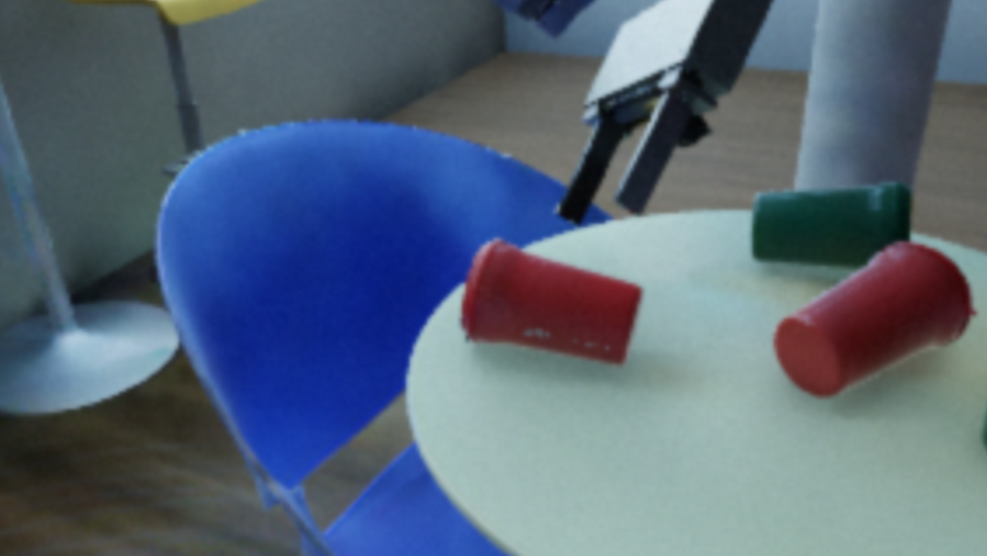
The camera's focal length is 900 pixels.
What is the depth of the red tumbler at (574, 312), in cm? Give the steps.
True size: about 12.5 cm
Opposite edges: (480, 289), (636, 328)
Apparent size = sqrt((636 - 480)^2 + (328 - 289)^2) = 161 px
Depth = focal length * true size / apparent size = 900 * 12.5 / 161 = 69.9 cm
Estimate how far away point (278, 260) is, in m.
0.989
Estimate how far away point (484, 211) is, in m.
1.110
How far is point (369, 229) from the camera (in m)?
1.072
